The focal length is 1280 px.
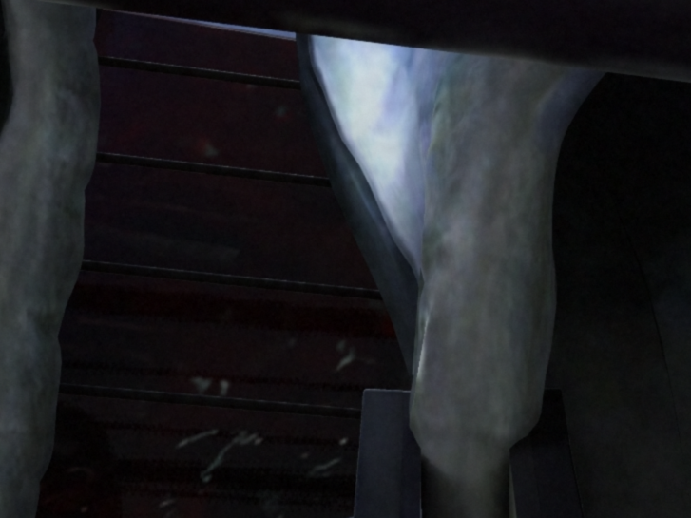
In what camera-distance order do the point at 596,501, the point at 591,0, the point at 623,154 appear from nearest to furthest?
the point at 591,0, the point at 596,501, the point at 623,154

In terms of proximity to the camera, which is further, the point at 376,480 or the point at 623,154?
the point at 623,154

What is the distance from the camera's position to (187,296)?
439 mm

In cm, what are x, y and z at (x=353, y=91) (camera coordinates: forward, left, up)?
(20.5, -0.1, 2.7)

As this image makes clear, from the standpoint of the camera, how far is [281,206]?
1.537ft

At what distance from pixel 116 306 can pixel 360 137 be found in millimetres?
244

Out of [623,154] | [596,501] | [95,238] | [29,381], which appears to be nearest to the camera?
[596,501]

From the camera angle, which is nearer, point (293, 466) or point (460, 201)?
point (460, 201)

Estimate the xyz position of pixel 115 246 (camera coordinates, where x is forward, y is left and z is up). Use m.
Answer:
(0.447, 0.079, 0.004)

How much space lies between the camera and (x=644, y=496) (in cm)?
17.8

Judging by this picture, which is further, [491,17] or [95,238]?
[95,238]

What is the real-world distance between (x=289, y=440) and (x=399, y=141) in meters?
0.236

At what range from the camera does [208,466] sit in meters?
0.402

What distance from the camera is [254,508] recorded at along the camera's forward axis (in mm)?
396

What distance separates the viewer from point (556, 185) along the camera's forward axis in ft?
0.708

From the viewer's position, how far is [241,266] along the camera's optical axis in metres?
0.450

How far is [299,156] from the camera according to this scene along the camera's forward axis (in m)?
0.484

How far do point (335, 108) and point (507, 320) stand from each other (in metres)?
0.076

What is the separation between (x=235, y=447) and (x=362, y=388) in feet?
0.156

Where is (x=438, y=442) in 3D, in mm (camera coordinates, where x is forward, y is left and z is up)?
(144, -10, -21)

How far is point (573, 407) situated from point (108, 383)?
0.256 m

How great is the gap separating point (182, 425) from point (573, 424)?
24.4 centimetres

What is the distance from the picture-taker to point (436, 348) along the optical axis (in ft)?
0.480
